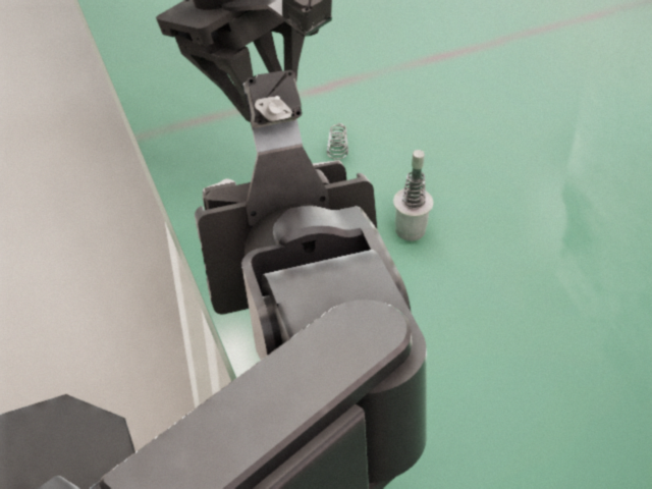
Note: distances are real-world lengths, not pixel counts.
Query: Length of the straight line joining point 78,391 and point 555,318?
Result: Approx. 101.5 cm
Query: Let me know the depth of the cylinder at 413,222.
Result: Approx. 77.7 cm
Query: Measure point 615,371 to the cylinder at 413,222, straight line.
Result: Approx. 18.6 cm
